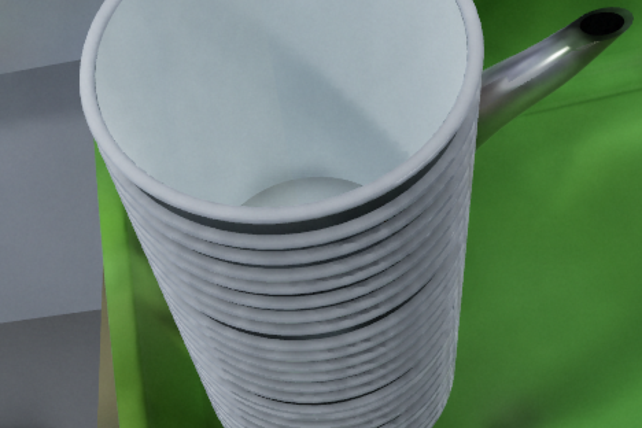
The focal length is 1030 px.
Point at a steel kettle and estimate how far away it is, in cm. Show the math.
Position in the image: (554, 58)
Endpoints: (527, 48), (558, 88)
Size in the image = √((558 − 527)² + (88 − 48)²) = 51 px
True size ≈ 1.8 cm
Distance from the camera = focal length × true size / size in the image = 1030 × 1.8 / 51 = 36.4 cm
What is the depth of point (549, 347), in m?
0.387
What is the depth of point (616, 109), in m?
0.439
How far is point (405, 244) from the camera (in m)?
0.189
